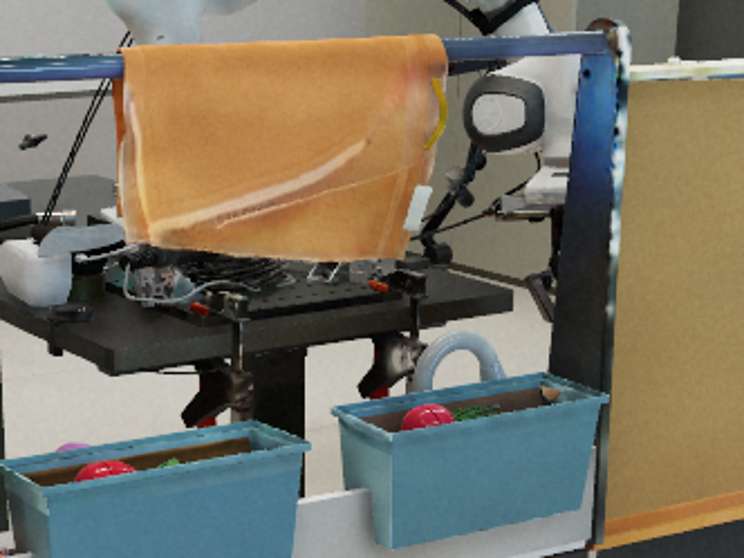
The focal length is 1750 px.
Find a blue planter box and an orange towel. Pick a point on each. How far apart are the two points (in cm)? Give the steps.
Blue planter box: at (254, 521), depth ≈ 153.4 cm
Orange towel: at (287, 187), depth ≈ 152.7 cm
Difference across the image ≈ 29.3 cm
Depth difference = 153.4 - 152.7 = 0.7 cm
Straight-line distance = √(difference across the image² + depth difference²) = √(29.3² + 0.7²) = 29.3 cm
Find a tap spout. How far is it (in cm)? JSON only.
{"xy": [471, 341], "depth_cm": 173.1}
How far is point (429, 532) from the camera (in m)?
1.64
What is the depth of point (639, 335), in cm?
179.6
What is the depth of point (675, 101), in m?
1.75
